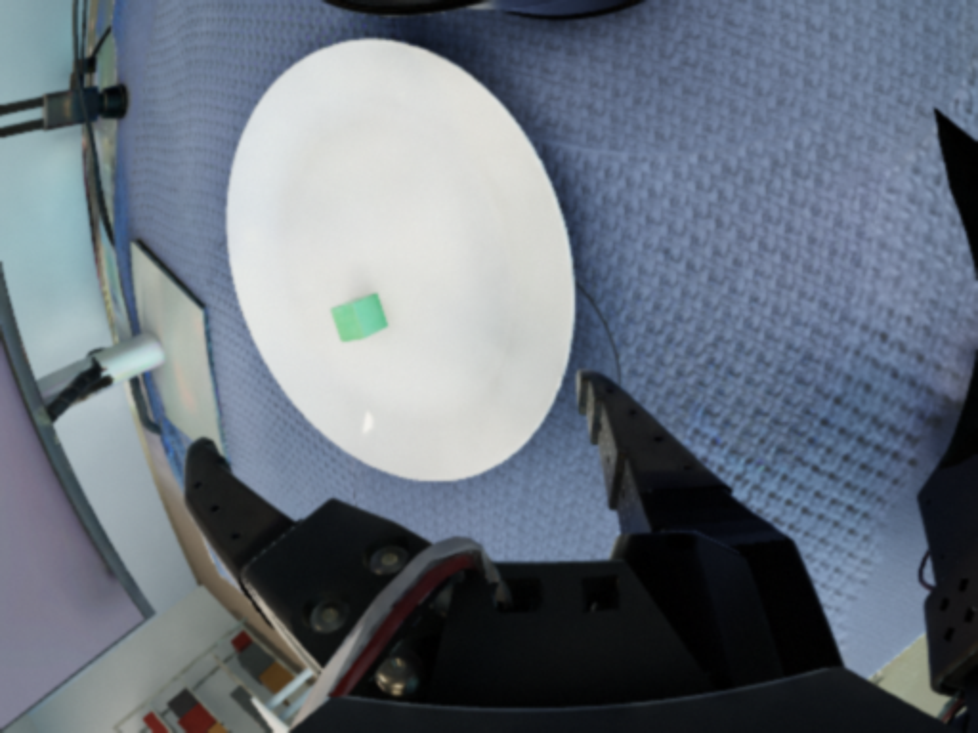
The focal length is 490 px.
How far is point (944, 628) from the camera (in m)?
0.072
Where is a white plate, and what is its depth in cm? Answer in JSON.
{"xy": [316, 195], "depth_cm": 26.2}
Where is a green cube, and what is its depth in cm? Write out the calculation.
Location: (354, 317)
Edges: (336, 326), (383, 310)
Size in the image = sqrt((383 - 336)**2 + (326 - 310)**2) = 50 px
Real size ~ 2.8 cm
Distance = focal length * real size / size in the image = 490 * 2.8 / 50 = 27.4 cm
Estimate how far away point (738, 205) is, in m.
0.160
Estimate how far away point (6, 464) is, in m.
0.275
